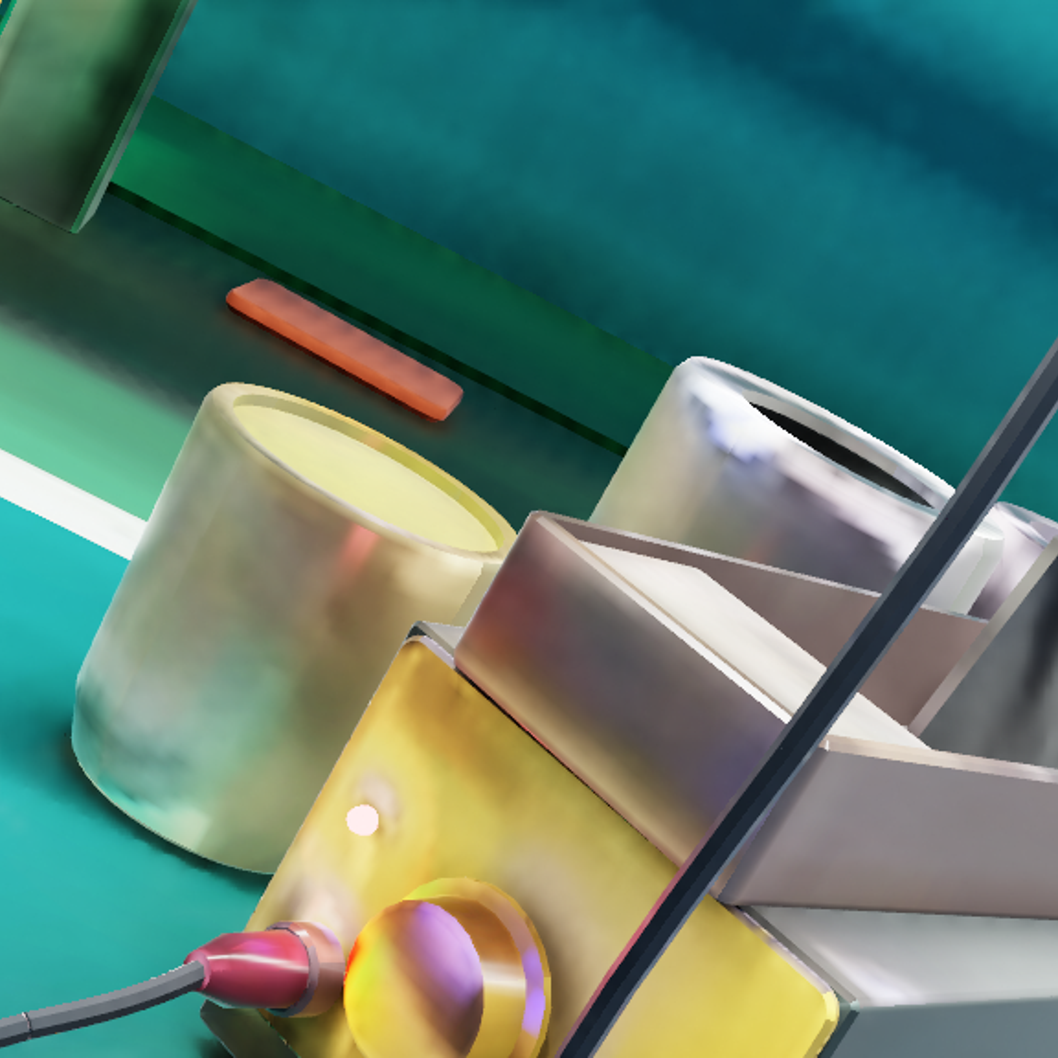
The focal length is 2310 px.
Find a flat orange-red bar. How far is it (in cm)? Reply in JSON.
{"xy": [351, 353], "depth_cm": 106.8}
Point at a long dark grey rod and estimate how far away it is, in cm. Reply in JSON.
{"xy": [981, 474], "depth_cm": 28.1}
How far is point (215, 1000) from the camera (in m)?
0.397
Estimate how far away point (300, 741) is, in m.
0.499
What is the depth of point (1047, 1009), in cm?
40.3
